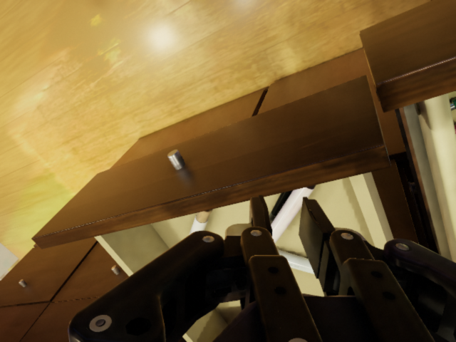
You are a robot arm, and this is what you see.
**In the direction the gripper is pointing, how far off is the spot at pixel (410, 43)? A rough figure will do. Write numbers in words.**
five centimetres

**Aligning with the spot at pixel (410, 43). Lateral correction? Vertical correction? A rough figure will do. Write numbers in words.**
right: eight centimetres, then up: nine centimetres

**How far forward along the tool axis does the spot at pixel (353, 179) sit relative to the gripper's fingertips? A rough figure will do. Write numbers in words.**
eight centimetres

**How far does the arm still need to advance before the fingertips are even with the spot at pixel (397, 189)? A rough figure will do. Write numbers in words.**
thirty centimetres

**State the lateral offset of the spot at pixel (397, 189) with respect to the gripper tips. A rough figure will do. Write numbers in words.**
right: twenty-three centimetres

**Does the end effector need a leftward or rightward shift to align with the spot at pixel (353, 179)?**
right

